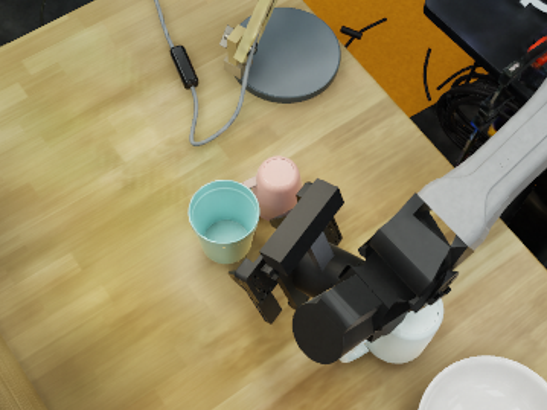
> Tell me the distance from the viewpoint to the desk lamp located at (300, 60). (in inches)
The distance from the camera to the desk lamp located at (300, 60) is 39.2 inches.
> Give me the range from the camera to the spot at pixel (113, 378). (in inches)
From where the picture was taken, the spot at pixel (113, 378) is about 32.6 inches away.
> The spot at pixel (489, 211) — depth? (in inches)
The camera sees the spot at pixel (489, 211) at a depth of 25.9 inches.
